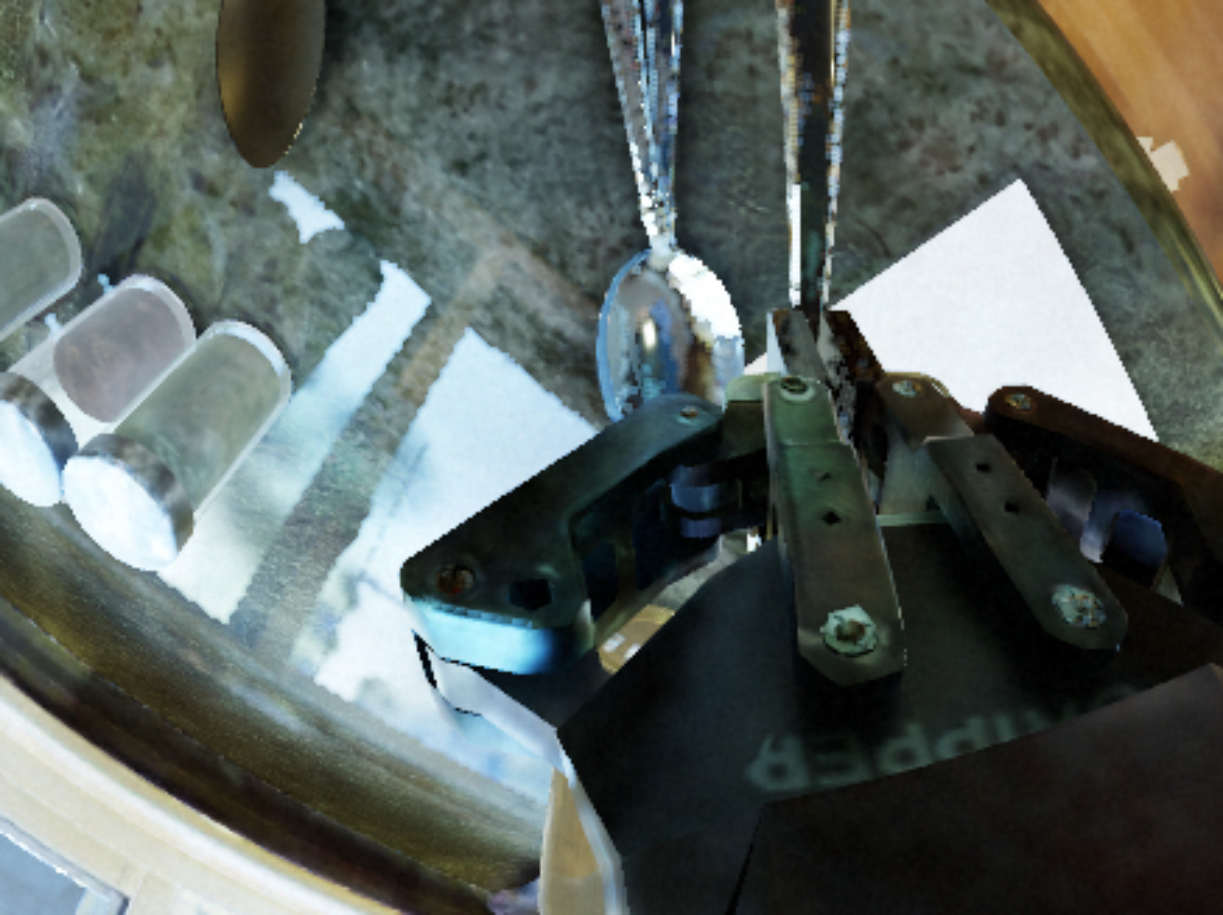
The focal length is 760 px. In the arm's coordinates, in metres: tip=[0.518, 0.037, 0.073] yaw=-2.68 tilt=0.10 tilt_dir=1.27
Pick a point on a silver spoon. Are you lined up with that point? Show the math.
Silver spoon: pixel (661, 328)
Where the gripper would land: (783, 241)
Gap right in the picture ≈ -0.036 m
Gap up in the picture ≈ -0.026 m
Picture right, in the arm's axes = (cos(yaw), sin(yaw)) = (cos(-2.68), sin(-2.68)) = (-0.895, -0.445)
Picture up, in the arm's axes = (-sin(yaw), cos(yaw)) = (0.445, -0.895)
Move = gap right × picture right + gap up × picture up = -0.036 × (-0.895, -0.445) + (-0.026) × (0.445, -0.895) = (0.021, 0.039) m
Goal = tip + move = (0.518, 0.037) + (0.021, 0.039) = (0.539, 0.076) m
Length of the move = √(0.021² + 0.039²) = 0.044 m
Lined up (within 0.02 m)? 0.044 ≥ 0.02, so no
